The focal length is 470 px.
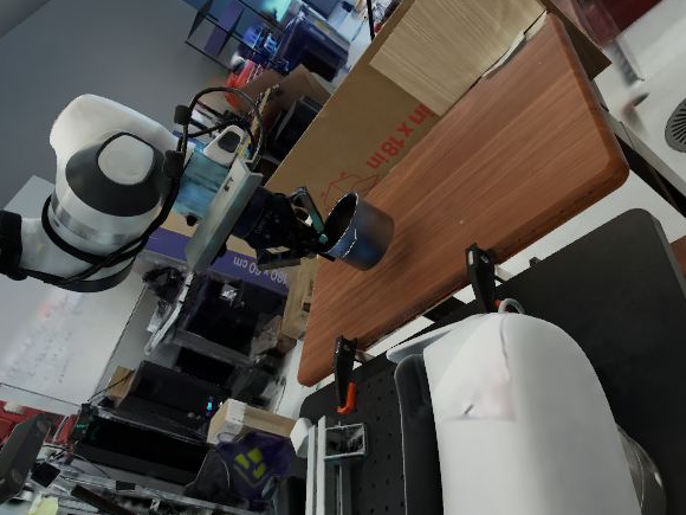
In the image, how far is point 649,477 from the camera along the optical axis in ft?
0.870

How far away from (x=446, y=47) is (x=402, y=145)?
0.185 metres

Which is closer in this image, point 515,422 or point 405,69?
point 515,422

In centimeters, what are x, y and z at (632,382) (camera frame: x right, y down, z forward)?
(21.3, 9.2, 33.4)

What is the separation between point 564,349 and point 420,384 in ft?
0.283

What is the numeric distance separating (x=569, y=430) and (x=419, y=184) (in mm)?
552

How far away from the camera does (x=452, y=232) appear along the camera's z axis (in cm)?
59.5

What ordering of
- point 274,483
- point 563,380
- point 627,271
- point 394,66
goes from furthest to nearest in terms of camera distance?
point 394,66, point 274,483, point 627,271, point 563,380

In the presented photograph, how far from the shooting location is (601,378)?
356 millimetres

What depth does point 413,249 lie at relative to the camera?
2.178 ft

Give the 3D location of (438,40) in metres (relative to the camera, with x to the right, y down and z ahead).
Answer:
(0.142, -0.321, 0.694)

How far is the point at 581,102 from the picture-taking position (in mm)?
491

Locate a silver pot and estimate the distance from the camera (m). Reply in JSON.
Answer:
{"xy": [362, 248], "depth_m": 0.623}

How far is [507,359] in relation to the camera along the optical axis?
9.55 inches

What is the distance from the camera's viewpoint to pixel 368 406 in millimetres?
596

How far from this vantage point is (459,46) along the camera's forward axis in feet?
2.285

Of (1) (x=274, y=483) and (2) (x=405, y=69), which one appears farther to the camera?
(2) (x=405, y=69)

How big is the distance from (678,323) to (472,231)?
261 mm
